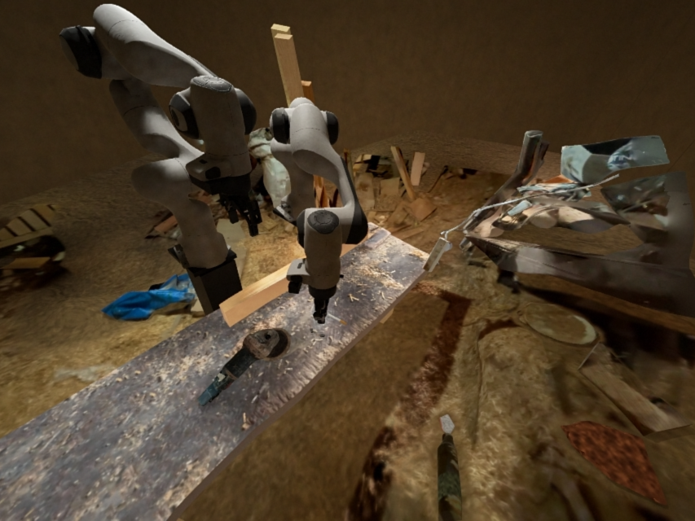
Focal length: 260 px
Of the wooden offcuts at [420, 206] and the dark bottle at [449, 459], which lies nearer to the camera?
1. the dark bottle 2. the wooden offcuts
1
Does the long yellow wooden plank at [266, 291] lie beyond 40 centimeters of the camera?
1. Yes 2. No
1
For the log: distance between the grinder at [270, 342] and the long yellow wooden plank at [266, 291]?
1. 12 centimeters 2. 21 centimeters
2
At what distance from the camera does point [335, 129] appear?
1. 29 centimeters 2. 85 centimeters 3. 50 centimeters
2
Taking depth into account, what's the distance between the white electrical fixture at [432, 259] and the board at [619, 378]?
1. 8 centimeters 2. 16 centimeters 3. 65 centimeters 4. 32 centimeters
3
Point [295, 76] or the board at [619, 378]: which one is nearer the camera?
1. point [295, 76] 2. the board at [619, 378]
2
